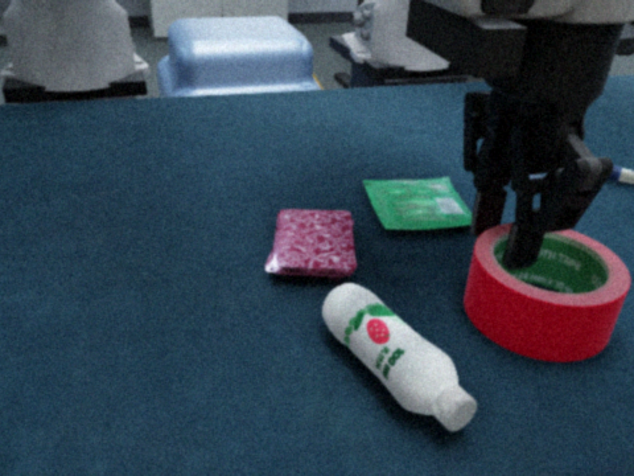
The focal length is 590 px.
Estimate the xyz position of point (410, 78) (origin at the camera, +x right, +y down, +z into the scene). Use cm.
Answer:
(14.3, -24.4, 89.6)

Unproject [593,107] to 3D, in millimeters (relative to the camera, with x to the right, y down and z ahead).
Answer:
(385, -181, 809)

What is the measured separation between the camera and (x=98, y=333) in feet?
1.258

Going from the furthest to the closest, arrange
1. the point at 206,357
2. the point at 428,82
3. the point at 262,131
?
the point at 428,82 > the point at 262,131 > the point at 206,357

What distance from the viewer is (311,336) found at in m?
0.388

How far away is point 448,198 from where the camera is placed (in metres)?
0.546

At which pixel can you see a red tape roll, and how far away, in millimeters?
(572, 333), 362 millimeters

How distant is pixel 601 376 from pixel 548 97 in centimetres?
17.7

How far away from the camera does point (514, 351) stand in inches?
14.96

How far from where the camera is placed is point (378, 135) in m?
0.691

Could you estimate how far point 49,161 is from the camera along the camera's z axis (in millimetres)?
596

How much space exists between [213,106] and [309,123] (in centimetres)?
13.2

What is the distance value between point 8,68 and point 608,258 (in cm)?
76.1

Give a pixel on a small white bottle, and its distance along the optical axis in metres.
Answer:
[429,374], 0.314 metres

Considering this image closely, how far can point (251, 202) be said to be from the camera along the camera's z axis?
540 millimetres

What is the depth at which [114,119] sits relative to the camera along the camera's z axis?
700 millimetres

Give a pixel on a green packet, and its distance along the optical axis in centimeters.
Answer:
[440, 198], 54.4 centimeters

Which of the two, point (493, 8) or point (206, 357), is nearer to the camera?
point (493, 8)

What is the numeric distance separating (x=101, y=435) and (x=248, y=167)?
0.342m

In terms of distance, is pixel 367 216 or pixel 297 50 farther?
pixel 297 50

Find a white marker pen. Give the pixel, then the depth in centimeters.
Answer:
(632, 176), 59.7 centimeters
